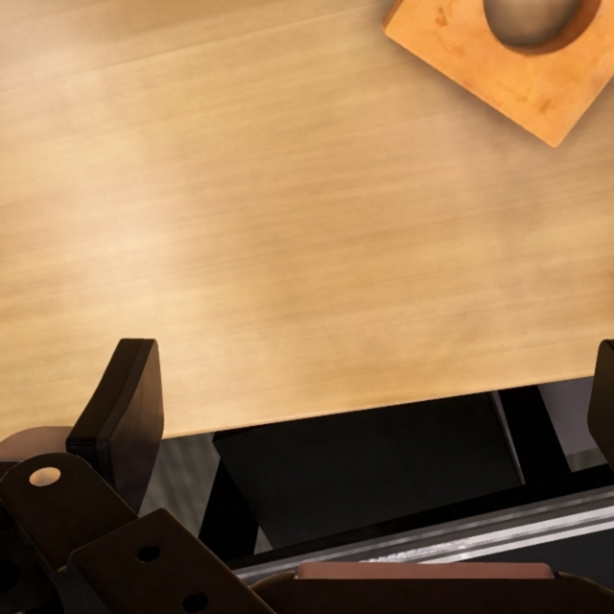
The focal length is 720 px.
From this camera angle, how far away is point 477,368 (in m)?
0.326

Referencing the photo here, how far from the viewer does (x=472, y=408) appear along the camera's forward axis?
1.044m

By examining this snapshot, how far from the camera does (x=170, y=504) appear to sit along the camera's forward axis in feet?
5.579

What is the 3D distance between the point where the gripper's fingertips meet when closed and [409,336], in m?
0.167

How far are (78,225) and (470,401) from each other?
823 mm

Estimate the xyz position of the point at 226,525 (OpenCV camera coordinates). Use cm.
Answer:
(-12.4, 33.7, 111.1)

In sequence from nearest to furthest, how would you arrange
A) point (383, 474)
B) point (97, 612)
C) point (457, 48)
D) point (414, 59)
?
point (97, 612) < point (457, 48) < point (414, 59) < point (383, 474)

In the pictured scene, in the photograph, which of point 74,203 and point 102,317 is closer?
point 74,203

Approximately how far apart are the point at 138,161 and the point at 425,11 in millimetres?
126

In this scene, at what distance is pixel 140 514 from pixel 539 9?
5.435 feet

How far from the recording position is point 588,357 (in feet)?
1.049

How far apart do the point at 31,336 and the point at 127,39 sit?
0.144 metres

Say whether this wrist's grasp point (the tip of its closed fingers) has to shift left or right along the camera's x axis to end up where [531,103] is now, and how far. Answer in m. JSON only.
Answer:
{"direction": "right", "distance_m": 0.064}

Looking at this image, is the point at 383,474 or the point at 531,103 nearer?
the point at 531,103

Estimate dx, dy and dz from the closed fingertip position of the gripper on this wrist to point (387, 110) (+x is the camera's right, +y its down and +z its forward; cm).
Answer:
(1.7, -8.4, 11.9)

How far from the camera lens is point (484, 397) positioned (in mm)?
1034

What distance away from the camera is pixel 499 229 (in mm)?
295

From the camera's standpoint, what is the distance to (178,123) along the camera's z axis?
0.283m

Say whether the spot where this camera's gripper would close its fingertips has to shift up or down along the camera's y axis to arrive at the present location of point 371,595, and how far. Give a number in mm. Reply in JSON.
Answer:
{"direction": "down", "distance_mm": 23}

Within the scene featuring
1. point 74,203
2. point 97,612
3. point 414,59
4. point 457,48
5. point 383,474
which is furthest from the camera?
point 383,474

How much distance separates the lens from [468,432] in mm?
1063

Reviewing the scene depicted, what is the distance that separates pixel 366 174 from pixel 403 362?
0.090 metres

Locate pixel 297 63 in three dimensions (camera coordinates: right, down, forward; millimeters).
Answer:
(-3, -91, 270)

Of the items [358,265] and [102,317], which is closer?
[358,265]

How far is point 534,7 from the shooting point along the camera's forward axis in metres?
0.255

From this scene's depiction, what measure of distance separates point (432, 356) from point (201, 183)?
0.127 meters

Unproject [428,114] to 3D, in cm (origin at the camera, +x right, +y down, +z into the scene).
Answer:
(4.6, -7.4, 27.5)
